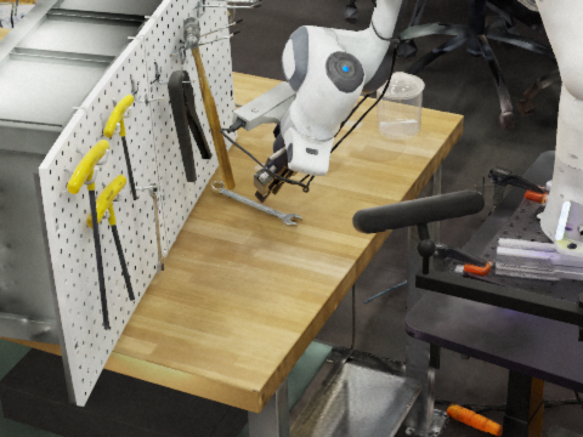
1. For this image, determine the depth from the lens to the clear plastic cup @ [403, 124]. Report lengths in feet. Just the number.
8.6
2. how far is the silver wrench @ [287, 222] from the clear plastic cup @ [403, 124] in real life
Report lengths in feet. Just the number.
1.2
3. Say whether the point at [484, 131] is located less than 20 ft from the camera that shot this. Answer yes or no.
Yes.
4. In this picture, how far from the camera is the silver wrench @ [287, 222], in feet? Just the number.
7.9
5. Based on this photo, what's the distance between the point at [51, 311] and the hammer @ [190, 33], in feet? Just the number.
1.7
